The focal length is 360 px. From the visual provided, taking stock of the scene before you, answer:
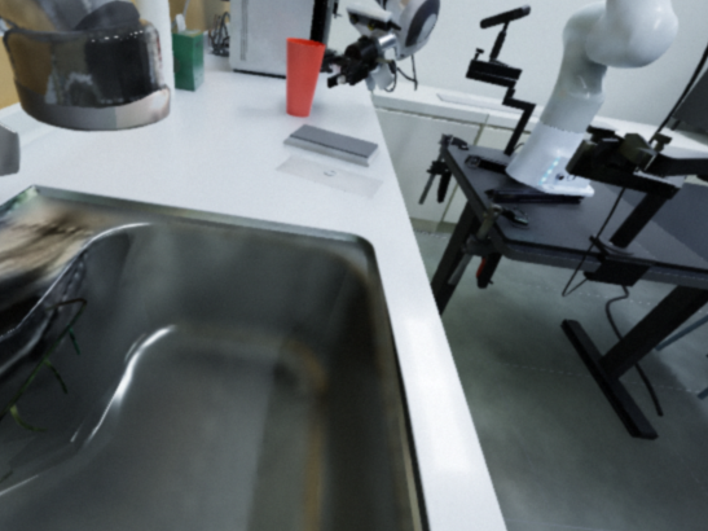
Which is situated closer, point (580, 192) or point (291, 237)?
point (291, 237)

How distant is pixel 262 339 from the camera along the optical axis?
1.826 feet

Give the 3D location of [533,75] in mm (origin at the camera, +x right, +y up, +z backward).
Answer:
(997, 1077, -2270)

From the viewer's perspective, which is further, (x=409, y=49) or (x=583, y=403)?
(x=583, y=403)

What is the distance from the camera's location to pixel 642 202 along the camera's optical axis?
2.689ft

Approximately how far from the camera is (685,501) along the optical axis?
50.51 inches

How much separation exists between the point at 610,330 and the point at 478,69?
1.458m

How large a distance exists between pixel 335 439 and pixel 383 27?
842mm

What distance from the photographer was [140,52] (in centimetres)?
14.6

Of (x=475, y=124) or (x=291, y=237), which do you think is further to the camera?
(x=475, y=124)

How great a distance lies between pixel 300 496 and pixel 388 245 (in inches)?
12.81

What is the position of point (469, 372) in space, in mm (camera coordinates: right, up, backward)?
(442, -434, -1502)

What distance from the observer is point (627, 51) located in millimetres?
803

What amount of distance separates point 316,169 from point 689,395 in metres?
1.939

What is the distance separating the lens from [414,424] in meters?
0.286

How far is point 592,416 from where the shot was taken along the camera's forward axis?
1.475m

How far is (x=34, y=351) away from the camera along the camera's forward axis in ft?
0.977

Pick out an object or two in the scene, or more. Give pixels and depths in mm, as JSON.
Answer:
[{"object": "faucet", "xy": [106, 44], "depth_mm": 133}, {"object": "dark grey rectangular slab", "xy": [357, 150], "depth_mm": 690}, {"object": "red cup", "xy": [302, 69], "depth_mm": 794}]
